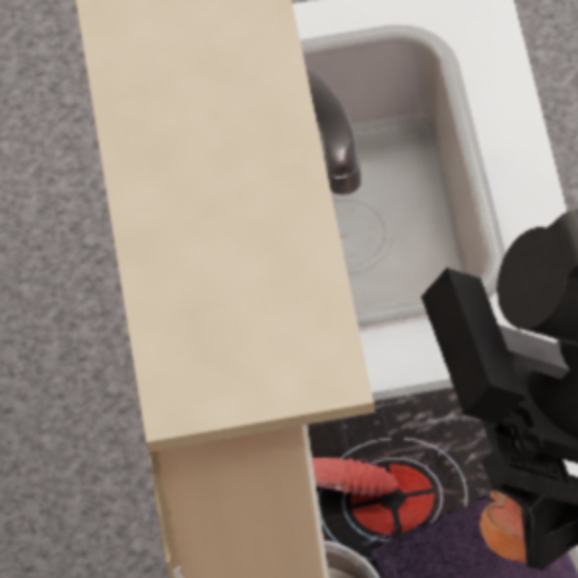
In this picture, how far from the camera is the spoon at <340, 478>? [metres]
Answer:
2.35 meters.
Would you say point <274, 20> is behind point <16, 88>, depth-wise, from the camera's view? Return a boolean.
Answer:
False
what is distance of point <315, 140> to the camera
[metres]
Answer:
1.97 meters.
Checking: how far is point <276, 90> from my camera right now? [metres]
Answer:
2.00 meters.
